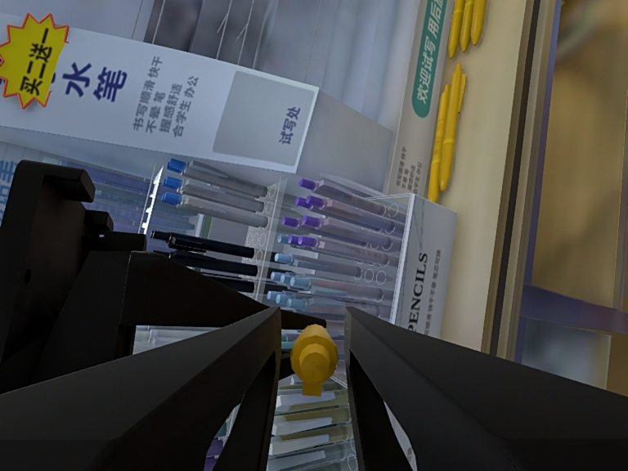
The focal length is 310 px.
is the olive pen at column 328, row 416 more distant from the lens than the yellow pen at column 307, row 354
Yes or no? Yes.
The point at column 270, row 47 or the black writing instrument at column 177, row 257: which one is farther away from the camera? The point at column 270, row 47.
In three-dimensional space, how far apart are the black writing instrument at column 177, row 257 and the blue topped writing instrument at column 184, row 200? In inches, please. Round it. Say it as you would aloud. Two inches.
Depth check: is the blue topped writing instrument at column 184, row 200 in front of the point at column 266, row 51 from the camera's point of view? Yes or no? Yes.
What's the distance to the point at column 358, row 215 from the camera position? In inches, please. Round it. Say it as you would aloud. Ten inches.
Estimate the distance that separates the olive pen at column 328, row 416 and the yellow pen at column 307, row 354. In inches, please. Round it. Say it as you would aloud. Nine inches.
